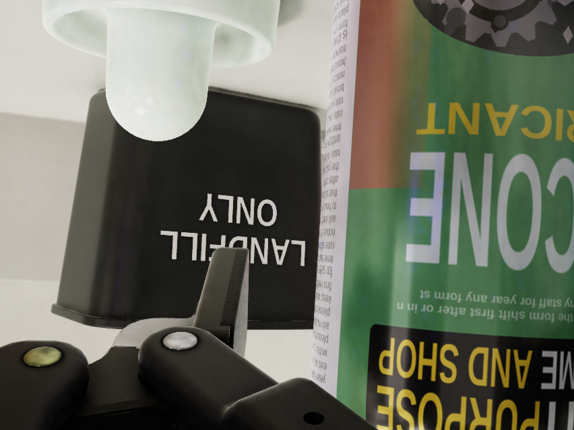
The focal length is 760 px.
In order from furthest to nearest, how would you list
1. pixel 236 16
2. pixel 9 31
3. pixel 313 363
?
1. pixel 9 31
2. pixel 236 16
3. pixel 313 363

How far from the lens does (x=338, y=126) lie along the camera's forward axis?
0.16 metres

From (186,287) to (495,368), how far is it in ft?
1.25

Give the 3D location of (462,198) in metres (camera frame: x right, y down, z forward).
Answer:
(0.032, -0.003, 0.140)

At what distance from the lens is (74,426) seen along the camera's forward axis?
0.339ft

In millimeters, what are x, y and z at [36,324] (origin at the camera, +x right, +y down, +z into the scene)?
(-231, 101, 704)

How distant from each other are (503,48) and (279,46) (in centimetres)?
28.3

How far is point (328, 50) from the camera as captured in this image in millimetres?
416

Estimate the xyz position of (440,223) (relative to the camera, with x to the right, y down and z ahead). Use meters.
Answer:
(0.028, 0.001, 0.141)

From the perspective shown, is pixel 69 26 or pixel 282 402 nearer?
pixel 282 402

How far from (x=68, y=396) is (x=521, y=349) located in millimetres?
80

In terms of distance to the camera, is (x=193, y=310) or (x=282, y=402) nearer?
(x=282, y=402)

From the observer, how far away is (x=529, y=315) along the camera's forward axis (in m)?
0.14

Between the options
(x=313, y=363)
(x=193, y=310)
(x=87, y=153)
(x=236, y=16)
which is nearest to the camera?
(x=313, y=363)

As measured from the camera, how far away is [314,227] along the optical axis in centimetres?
56.3

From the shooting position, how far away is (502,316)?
5.41 inches

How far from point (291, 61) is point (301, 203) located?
139 mm

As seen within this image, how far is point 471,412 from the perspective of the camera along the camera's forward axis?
137mm

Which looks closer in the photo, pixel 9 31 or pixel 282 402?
pixel 282 402

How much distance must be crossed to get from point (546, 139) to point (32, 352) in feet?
0.31

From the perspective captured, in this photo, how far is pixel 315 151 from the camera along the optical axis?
0.57 meters

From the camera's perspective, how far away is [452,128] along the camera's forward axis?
0.14 metres
